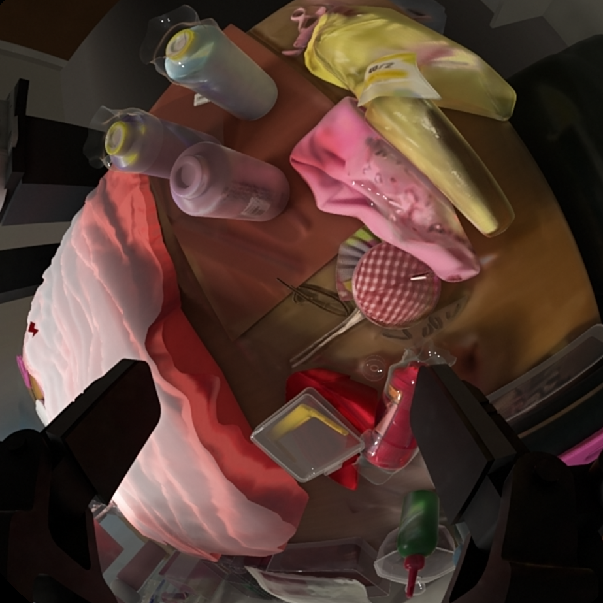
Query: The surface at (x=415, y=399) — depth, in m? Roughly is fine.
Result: approximately 0.07 metres
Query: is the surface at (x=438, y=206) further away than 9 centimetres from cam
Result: yep
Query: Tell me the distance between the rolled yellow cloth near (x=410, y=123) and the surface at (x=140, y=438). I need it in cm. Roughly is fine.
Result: approximately 22 centimetres
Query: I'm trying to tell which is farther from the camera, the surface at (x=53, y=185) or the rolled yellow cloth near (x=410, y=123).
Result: the surface at (x=53, y=185)
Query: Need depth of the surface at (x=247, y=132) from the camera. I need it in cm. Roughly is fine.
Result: approximately 25 centimetres
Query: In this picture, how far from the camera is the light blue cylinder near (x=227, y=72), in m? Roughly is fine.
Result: approximately 0.16 metres
